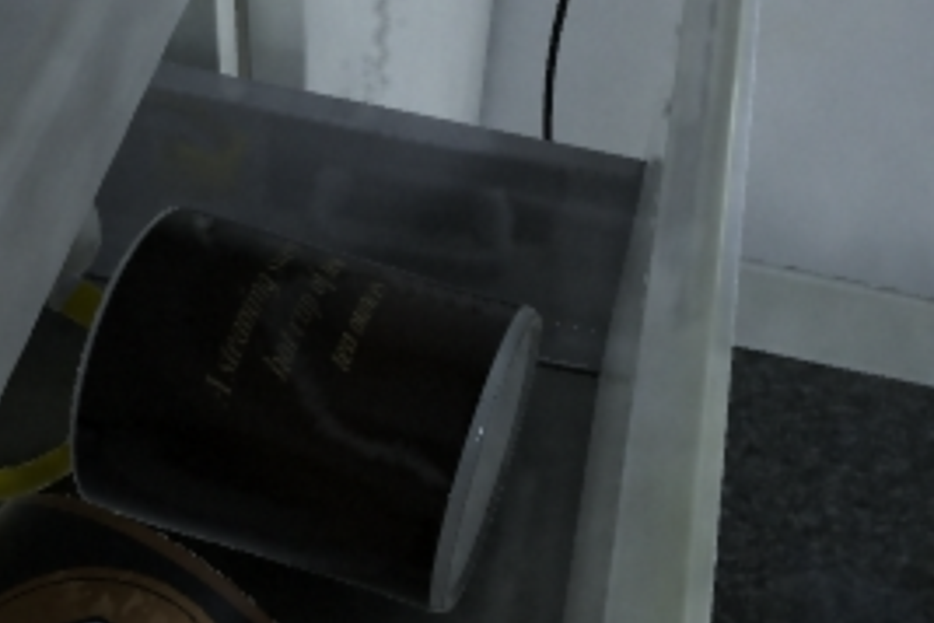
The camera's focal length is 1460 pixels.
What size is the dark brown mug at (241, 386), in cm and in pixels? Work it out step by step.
Real size ≈ 12.1 cm
Edges: (87, 340), (507, 466)
Size in pixels = √((507 − 87)² + (466 − 340)²) = 438 px
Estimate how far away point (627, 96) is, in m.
1.225
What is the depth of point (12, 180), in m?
0.235
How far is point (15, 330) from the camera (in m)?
0.249
